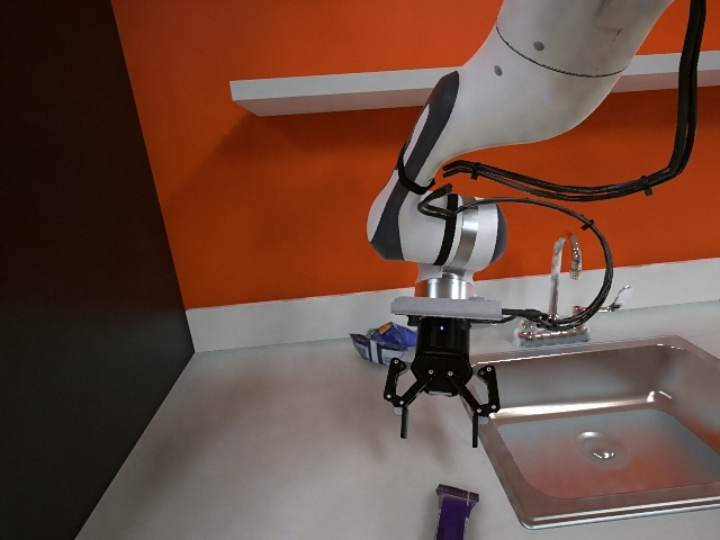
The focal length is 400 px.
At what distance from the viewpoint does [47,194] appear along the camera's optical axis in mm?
495

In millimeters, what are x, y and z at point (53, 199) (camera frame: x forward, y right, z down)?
(504, -383, -88)

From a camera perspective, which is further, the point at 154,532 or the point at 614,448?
the point at 614,448

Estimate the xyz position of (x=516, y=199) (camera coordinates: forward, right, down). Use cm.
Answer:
(50.5, 19.7, -8.8)

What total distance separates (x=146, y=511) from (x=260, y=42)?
2.456 feet

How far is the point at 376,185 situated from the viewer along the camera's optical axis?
0.812m

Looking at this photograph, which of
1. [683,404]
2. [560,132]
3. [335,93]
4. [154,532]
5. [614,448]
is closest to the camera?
[560,132]

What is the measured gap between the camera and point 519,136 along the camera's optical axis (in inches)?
13.99

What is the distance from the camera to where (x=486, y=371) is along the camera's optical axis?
0.534 m

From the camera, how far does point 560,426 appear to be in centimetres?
74.4

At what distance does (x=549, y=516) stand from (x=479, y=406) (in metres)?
0.135

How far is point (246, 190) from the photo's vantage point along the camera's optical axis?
800 millimetres

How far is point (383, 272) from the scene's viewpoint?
872mm

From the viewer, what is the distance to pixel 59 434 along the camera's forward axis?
1.561 feet

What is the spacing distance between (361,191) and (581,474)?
2.039 ft

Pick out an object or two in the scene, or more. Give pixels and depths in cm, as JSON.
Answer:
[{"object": "purple snack bar", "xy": [455, 518], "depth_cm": 43.6}, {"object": "blue snack bag", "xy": [372, 348], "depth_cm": 77.4}]

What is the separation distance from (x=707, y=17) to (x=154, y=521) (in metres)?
1.217

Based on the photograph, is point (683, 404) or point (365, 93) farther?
point (683, 404)
